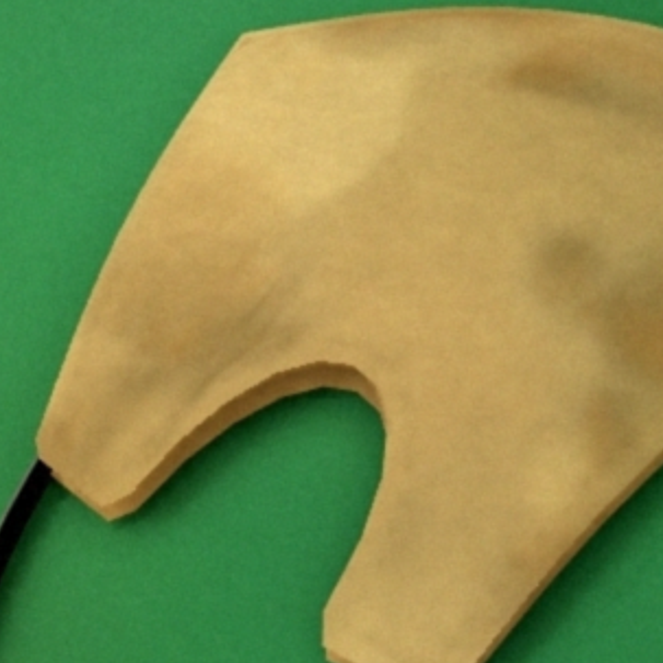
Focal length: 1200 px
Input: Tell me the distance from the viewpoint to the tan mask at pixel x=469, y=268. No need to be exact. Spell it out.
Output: six inches
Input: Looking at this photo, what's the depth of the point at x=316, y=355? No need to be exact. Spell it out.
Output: six inches
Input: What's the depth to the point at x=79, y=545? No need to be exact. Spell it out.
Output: six inches
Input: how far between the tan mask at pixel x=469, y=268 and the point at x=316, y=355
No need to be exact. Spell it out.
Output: one inch
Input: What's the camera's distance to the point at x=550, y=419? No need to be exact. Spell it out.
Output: six inches
